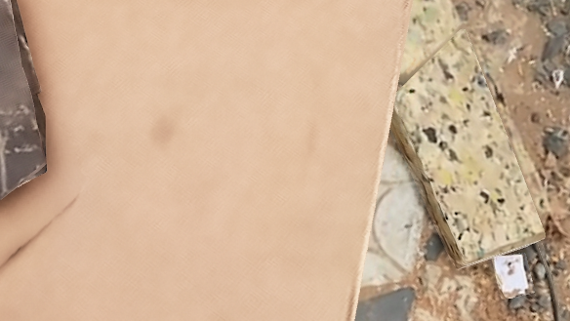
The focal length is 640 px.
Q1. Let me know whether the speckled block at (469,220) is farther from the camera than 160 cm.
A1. No.

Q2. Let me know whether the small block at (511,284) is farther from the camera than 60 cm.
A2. Yes.

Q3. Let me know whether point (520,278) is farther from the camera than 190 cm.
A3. No.

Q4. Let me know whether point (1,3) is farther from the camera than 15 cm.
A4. Yes.

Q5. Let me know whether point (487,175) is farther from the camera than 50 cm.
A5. Yes.

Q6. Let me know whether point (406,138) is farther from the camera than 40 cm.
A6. Yes.

